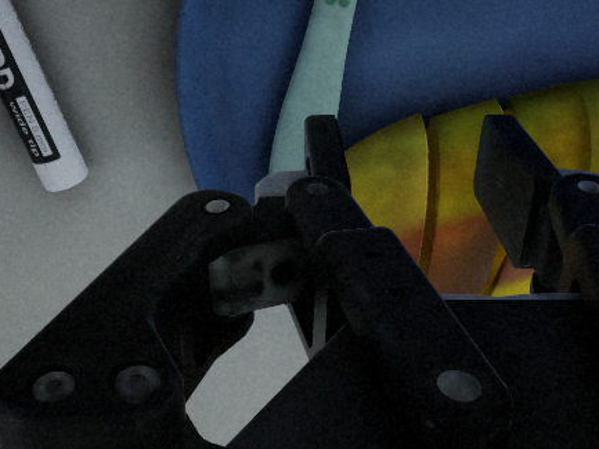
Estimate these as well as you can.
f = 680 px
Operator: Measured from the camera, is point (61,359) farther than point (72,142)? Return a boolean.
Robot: false
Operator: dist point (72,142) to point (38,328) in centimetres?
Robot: 9.9
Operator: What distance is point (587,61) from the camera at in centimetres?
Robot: 24.3
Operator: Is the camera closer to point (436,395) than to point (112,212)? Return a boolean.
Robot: true
